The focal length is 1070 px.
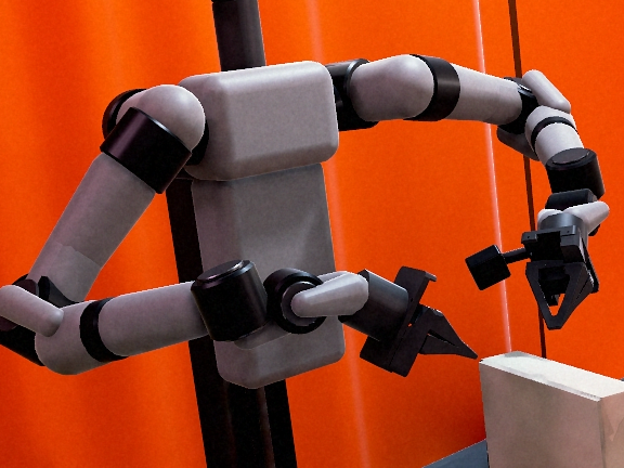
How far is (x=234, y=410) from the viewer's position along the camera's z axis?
152.3 centimetres

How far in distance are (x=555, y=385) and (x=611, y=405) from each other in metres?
0.068

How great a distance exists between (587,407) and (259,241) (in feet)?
1.680

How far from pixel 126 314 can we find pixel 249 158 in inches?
13.97

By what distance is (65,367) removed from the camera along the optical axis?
1091 millimetres

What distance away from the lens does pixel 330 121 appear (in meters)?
1.394

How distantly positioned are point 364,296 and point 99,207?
33.8 centimetres

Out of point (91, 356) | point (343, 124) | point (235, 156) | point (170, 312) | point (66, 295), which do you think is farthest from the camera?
point (343, 124)

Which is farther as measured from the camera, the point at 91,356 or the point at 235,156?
the point at 235,156

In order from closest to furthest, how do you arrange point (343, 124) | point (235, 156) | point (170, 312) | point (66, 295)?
point (170, 312) < point (66, 295) < point (235, 156) < point (343, 124)

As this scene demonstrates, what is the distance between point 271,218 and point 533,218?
1189 mm

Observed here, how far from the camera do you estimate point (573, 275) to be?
1168 millimetres

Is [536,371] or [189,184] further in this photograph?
[189,184]

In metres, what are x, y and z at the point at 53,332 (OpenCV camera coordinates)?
(-0.260, 0.099, 1.079)

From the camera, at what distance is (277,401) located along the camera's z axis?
5.099ft

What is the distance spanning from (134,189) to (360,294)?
0.318m

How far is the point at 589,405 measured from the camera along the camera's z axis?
1018mm

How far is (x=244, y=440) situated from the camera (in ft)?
4.989

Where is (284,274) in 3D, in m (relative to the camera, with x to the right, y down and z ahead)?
(-0.026, 0.038, 1.001)

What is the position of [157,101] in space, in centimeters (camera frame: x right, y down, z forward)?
(-17.1, -14.7, 118.5)

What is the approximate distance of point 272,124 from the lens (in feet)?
4.405

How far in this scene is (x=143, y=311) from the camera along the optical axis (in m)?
1.023

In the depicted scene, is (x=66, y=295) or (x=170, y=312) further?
(x=66, y=295)
